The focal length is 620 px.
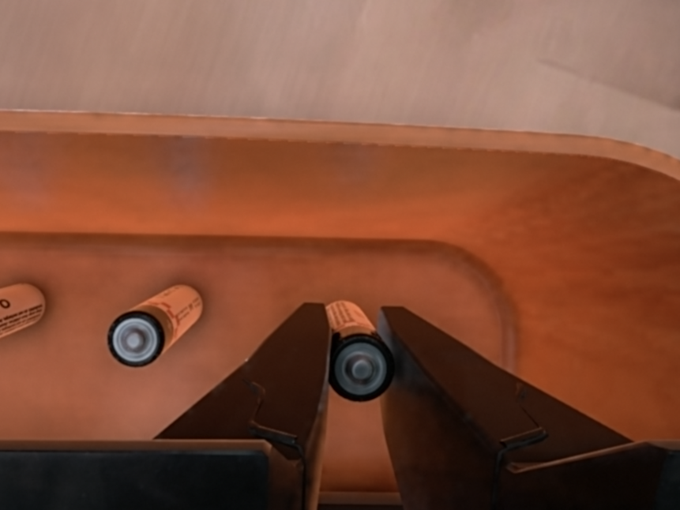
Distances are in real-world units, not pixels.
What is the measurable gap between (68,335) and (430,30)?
119 mm

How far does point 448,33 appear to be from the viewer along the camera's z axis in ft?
0.514

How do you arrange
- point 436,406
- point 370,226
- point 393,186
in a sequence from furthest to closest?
1. point 370,226
2. point 393,186
3. point 436,406

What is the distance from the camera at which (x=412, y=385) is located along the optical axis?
0.085 metres

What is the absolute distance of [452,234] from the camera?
0.141m

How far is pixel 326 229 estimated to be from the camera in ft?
0.456

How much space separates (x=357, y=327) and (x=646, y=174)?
0.151 ft

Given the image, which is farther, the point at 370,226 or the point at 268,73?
the point at 268,73

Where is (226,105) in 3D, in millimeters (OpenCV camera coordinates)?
(-29, -38, 154)

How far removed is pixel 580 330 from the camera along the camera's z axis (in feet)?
0.430

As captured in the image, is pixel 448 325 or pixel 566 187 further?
pixel 448 325

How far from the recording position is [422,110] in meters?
0.157

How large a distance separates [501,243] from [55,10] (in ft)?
0.401

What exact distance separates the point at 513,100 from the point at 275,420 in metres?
0.122

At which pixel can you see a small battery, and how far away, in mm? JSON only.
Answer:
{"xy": [354, 341], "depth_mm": 91}

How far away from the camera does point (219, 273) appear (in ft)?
0.502

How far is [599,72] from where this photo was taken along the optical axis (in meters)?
0.160

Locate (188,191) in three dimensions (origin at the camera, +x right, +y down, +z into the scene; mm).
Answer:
(-26, -11, 104)
